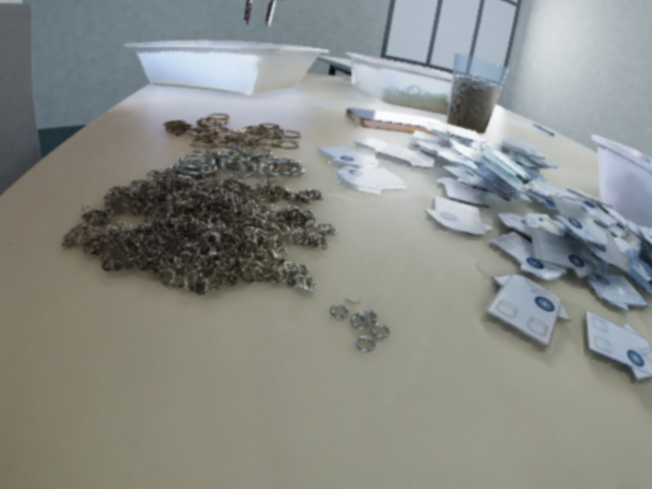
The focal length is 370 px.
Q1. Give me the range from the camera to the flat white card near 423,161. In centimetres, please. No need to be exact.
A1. 34 centimeters

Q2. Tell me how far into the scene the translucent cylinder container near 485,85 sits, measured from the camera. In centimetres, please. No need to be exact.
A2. 51 centimeters

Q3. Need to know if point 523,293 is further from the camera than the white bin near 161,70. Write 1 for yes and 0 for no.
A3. 0

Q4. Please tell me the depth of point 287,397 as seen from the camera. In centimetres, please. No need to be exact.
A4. 11 centimeters

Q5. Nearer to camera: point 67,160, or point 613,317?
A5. point 613,317

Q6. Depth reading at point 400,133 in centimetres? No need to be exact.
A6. 45 centimeters

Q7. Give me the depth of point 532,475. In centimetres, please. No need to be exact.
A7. 9 centimeters

